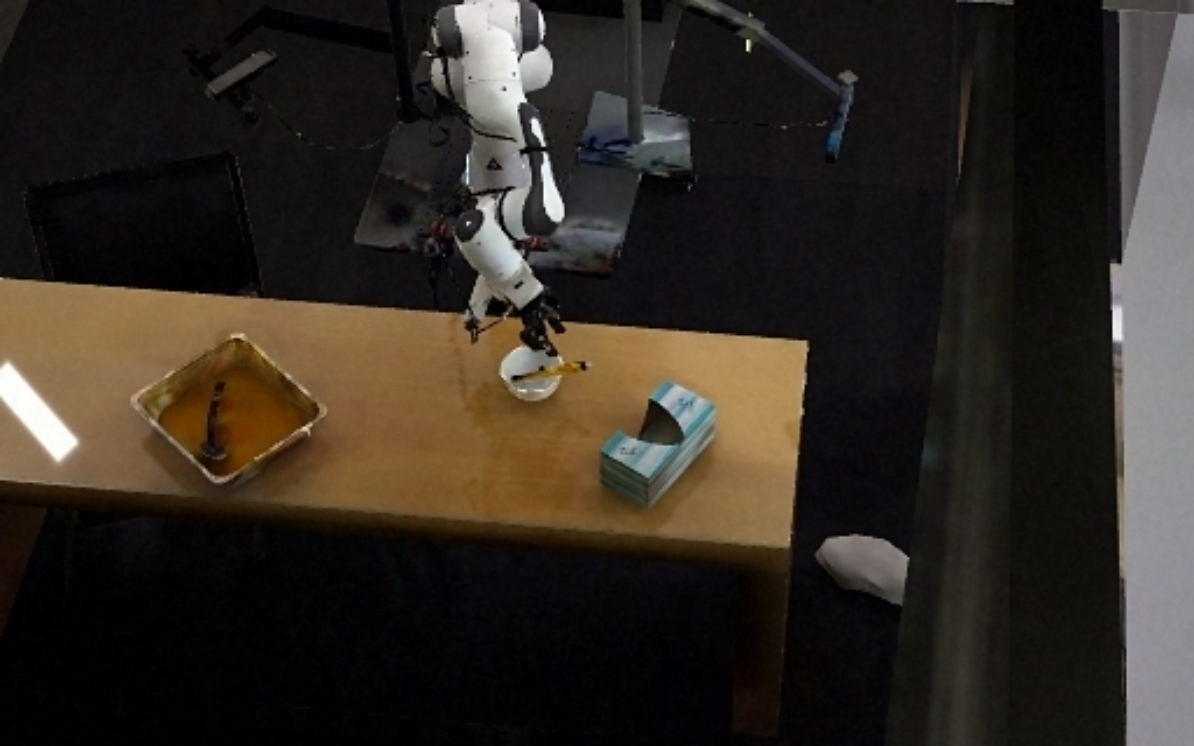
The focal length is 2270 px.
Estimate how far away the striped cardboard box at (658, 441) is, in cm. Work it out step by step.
Real size ≈ 25.0 cm
Edge pixels: (615, 490), (700, 396)
Size in pixels = √((700 - 615)² + (490 - 396)²) = 127 px
Distance from the camera = focal length · real size / size in pixels = 2270 · 25.0 / 127 = 446.9 cm
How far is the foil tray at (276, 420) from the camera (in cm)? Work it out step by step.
Real size ≈ 26.2 cm
Edge pixels: (183, 454), (272, 361)
Size in pixels = √((272 - 183)² + (454 - 361)²) = 129 px
Distance from the camera = focal length · real size / size in pixels = 2270 · 26.2 / 129 = 461.0 cm
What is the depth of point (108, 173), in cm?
487.9
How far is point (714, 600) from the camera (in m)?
5.26
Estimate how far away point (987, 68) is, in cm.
303.5
